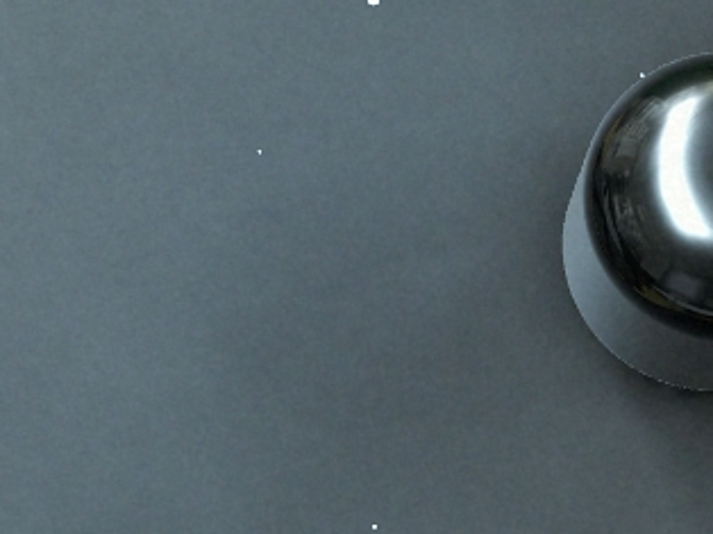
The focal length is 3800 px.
The surface at column 493, row 146 is how far from the camera? (in millimetres) Return JSON.
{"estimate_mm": 695}
The surface at column 577, row 96 is how far from the camera? (in millimetres) Return JSON.
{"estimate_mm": 697}
The surface at column 330, row 507 is how far from the camera? (in millimetres) Return JSON.
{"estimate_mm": 678}
The surface at column 430, row 264 is how far from the camera? (in millimetres) Return JSON.
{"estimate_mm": 689}
The surface at column 546, row 107 is how far from the camera? (in millimetres) Return JSON.
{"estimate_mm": 697}
The surface at column 396, row 310 is how far from the camera? (in millimetres) Return JSON.
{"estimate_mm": 687}
Where along the depth axis is the surface at column 353, row 430, counting from the camera? (in millimetres) Return JSON.
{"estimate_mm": 681}
If you measured straight from the surface at column 577, row 96 to the surface at column 493, row 146 with a ruler, what would you get? (in millimetres) Return JSON.
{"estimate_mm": 18}
